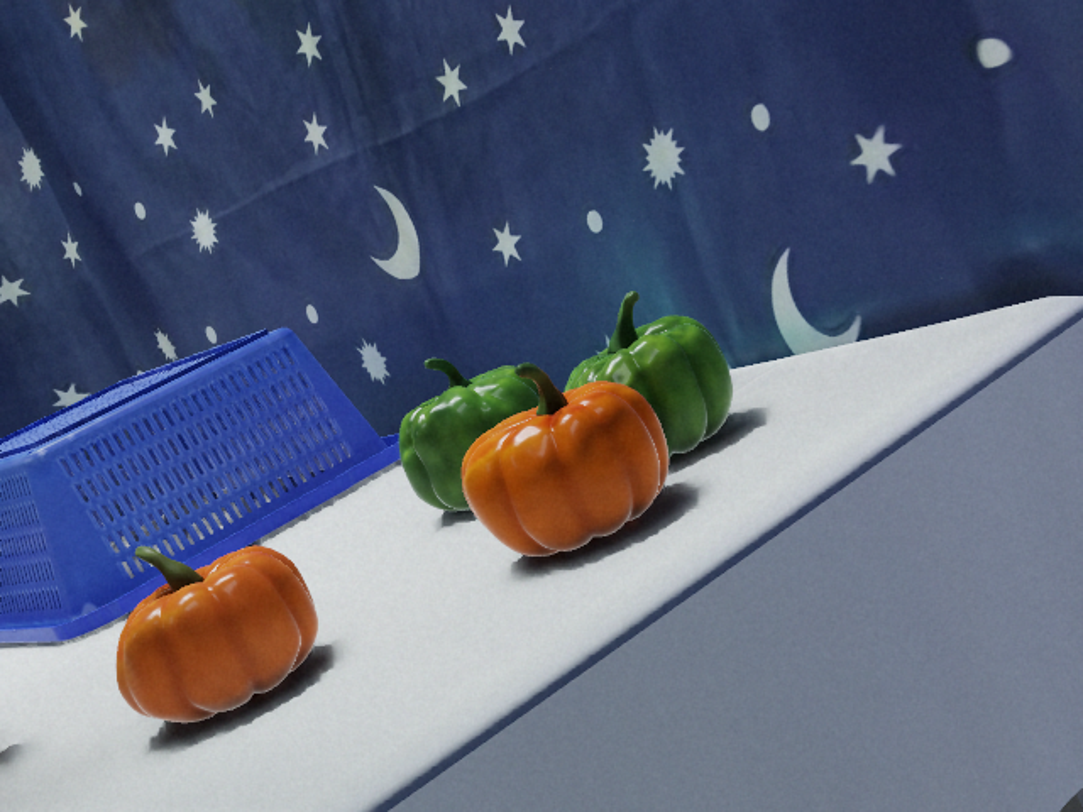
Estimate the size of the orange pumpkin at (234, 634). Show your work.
True span ≈ 7.7 cm
Endpoints: (120, 634), (317, 634)
Span in the image = 317 - 120 = 197 px
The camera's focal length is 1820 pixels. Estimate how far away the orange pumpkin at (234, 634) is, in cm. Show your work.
Distance from the camera = focal length · true span / span in the image = 1820 · 7.7 / 197 = 71.1 cm
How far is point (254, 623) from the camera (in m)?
0.700
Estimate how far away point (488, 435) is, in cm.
73.4
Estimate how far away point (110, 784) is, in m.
0.689
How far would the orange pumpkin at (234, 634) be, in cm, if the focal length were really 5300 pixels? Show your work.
Distance from the camera = focal length · true span / span in the image = 5300 · 7.7 / 197 = 207.2 cm
